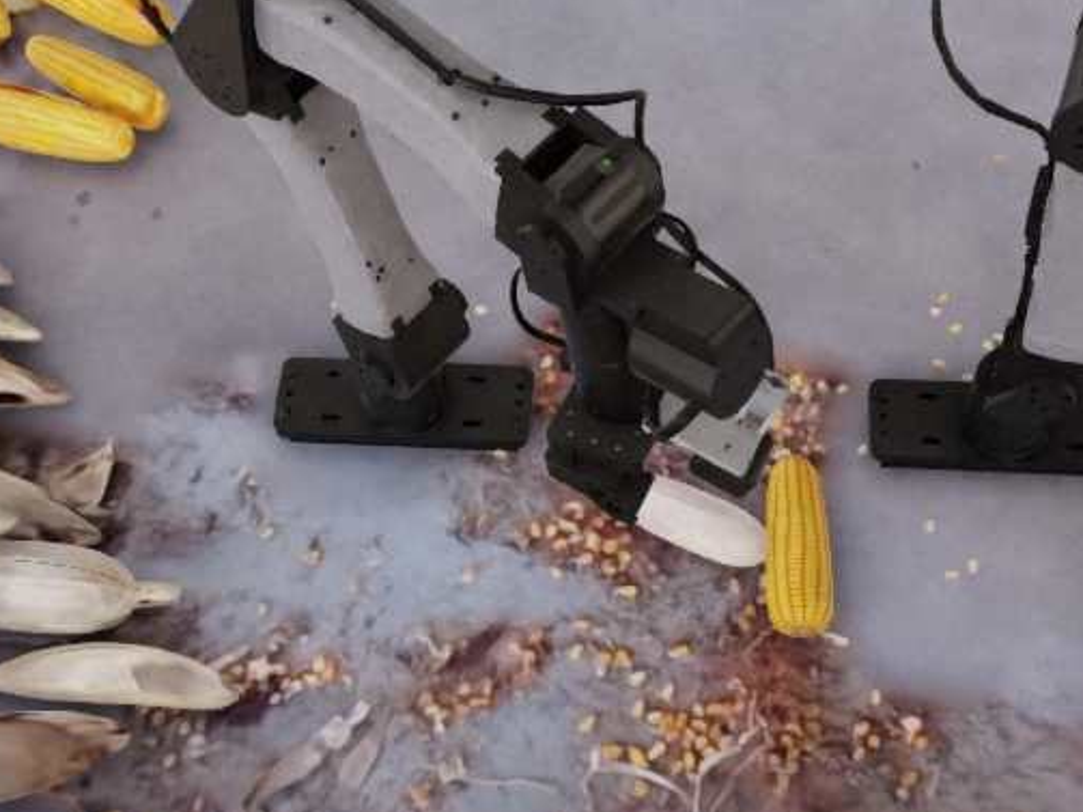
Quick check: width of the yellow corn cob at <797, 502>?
A gripper closing on the yellow corn cob at <797, 502> needs an opening of about 43 millimeters.

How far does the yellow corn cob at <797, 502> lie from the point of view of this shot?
The photo places the yellow corn cob at <797, 502> at a depth of 1193 millimeters.

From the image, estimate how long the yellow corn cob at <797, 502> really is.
The object referred to as the yellow corn cob at <797, 502> is roughly 140 millimeters long.

